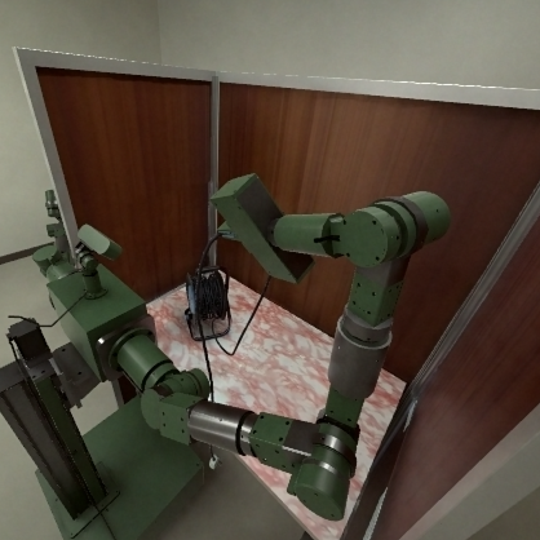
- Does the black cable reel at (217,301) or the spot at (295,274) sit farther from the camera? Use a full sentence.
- For the black cable reel at (217,301) versus the spot at (295,274), the deeper object is the black cable reel at (217,301).
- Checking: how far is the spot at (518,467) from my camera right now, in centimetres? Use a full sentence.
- The camera is separated from the spot at (518,467) by 31.0cm.
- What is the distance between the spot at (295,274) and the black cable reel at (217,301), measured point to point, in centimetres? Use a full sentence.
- The direct distance between the spot at (295,274) and the black cable reel at (217,301) works out to 83.1cm.
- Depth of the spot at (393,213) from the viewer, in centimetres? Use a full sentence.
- From the viewpoint of this photo, the spot at (393,213) is 24.7cm away.
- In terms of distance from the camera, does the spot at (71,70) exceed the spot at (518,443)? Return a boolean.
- true
